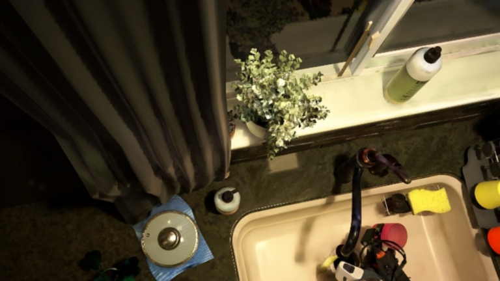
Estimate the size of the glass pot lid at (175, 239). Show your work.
Actual size ≈ 15.6 cm
Edges: (140, 239), (199, 239)
Size in pixels = 199 − 140 = 59 px
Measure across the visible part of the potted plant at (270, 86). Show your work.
Actual size ≈ 18.0 cm
Edges: (248, 56), (303, 129)
Size in pixels = √((303 − 248)² + (129 − 56)²) = 91 px
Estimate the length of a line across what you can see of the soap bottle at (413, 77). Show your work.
Actual size ≈ 6.0 cm
Edges: (402, 66), (422, 86)
Size in pixels = √((422 − 402)² + (86 − 66)²) = 28 px
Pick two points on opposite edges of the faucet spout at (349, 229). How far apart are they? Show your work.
Actual size ≈ 19.6 cm
Edges: (343, 259), (361, 182)
Size in pixels = √((361 − 343)² + (259 − 182)²) = 79 px
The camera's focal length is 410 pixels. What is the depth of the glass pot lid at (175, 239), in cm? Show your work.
Depth = focal length × actual size / size in pixels = 410 × 15.6 / 59 = 108.4 cm
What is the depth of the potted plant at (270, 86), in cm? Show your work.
Depth = focal length × actual size / size in pixels = 410 × 18.0 / 91 = 81.1 cm
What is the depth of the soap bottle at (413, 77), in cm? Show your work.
Depth = focal length × actual size / size in pixels = 410 × 6.0 / 28 = 87.9 cm
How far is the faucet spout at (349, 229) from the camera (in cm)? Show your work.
Depth = focal length × actual size / size in pixels = 410 × 19.6 / 79 = 101.7 cm
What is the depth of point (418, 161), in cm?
123.9
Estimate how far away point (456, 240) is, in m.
1.308
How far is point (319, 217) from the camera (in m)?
1.376
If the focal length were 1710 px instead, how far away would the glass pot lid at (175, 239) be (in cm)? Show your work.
Depth = focal length × actual size / size in pixels = 1710 × 15.6 / 59 = 452.1 cm
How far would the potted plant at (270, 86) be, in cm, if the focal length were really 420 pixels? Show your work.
Depth = focal length × actual size / size in pixels = 420 × 18.0 / 91 = 83.1 cm
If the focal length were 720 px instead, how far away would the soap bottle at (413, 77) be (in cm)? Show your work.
Depth = focal length × actual size / size in pixels = 720 × 6.0 / 28 = 154.3 cm
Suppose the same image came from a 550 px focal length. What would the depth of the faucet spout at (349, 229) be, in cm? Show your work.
Depth = focal length × actual size / size in pixels = 550 × 19.6 / 79 = 136.5 cm
